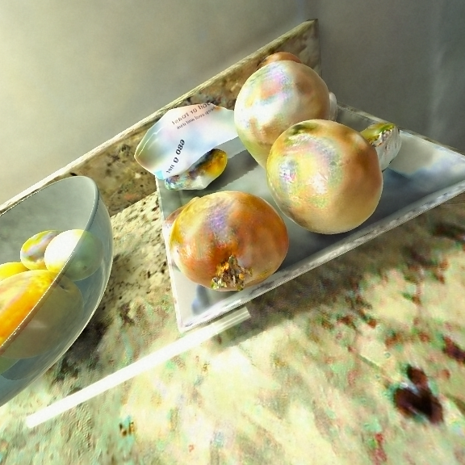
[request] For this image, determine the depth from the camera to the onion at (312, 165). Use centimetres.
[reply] 14.7 cm
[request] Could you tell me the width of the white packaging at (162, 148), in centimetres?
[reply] 12.2 cm
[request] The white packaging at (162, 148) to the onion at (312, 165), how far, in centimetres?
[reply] 18.8 cm
